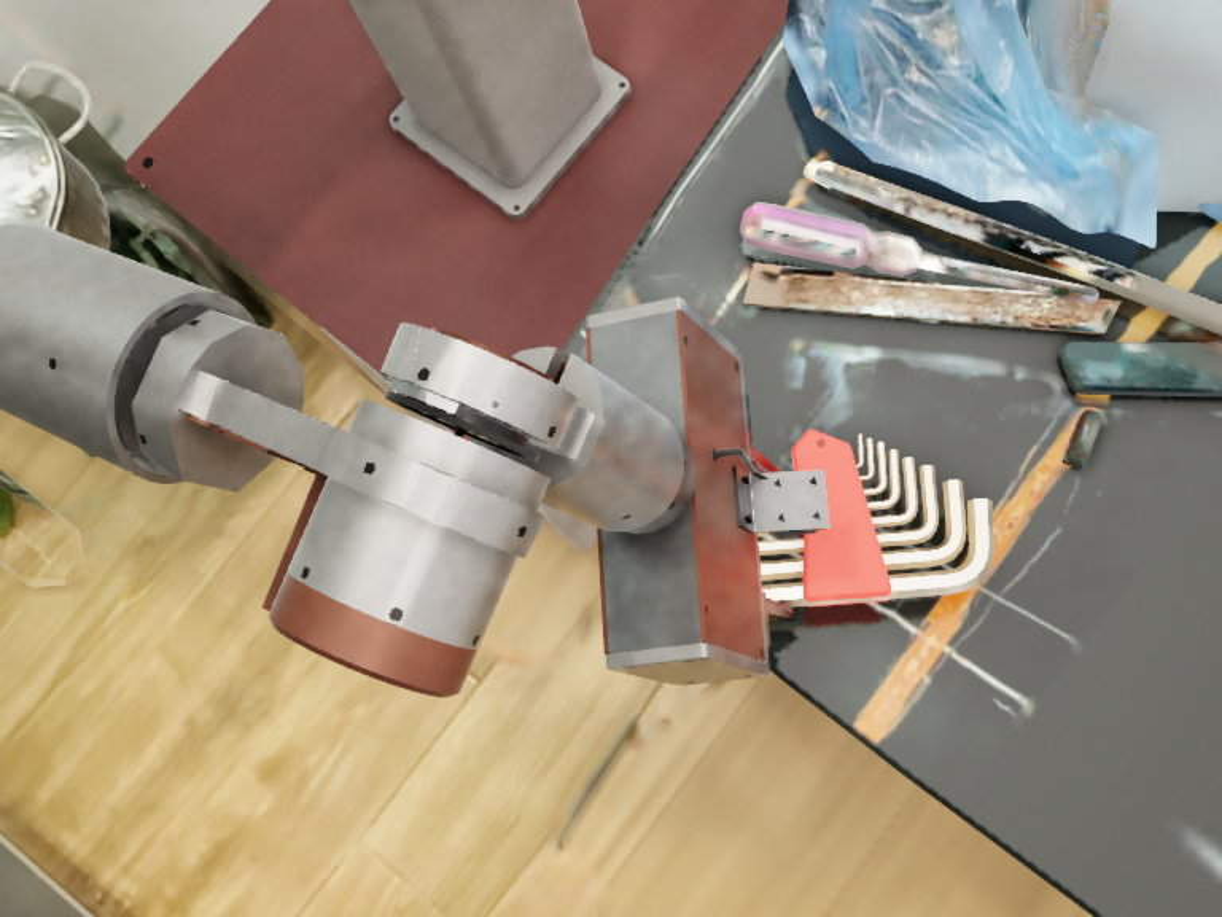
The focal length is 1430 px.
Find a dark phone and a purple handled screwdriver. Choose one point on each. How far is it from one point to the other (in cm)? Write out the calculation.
Dark phone: at (1173, 370), depth ≈ 75.9 cm
Purple handled screwdriver: at (812, 233), depth ≈ 78.8 cm
Offset across the image ≈ 20.4 cm
Depth offset = 78.8 - 75.9 = 2.9 cm
Straight-line distance = √(offset across the image² + depth offset²) = √(20.4² + 2.9²) = 20.6 cm
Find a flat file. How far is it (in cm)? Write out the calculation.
Pixel: (799, 288)
Opposite edges: (747, 283), (1110, 320)
Apparent size = √((1110 - 747)² + (320 - 283)²) = 365 px
True size ≈ 19.8 cm
Depth = focal length × true size / apparent size = 1430 × 19.8 / 365 = 77.6 cm
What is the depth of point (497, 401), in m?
0.43
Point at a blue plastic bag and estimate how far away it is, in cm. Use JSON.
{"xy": [976, 91], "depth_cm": 74.1}
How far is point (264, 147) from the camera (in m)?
1.44
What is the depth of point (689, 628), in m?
0.56
